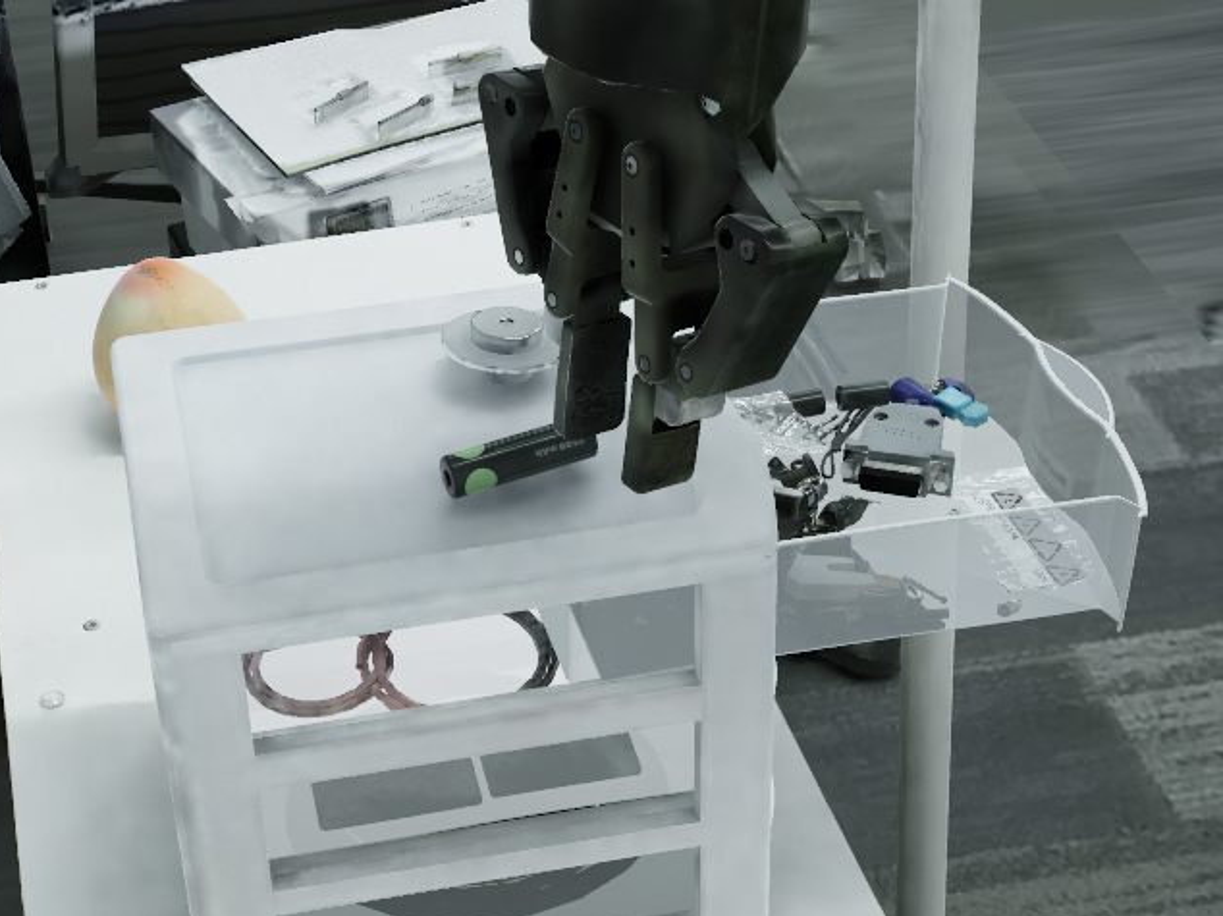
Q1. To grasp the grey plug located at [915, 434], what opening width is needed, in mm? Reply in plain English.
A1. The grey plug located at [915, 434] has a width of 39 mm.

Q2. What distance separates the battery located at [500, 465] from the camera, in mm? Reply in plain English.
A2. In camera coordinates, the battery located at [500, 465] has a depth of 767 mm.

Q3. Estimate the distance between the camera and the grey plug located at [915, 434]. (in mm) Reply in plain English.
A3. The grey plug located at [915, 434] is at a depth of 872 mm.

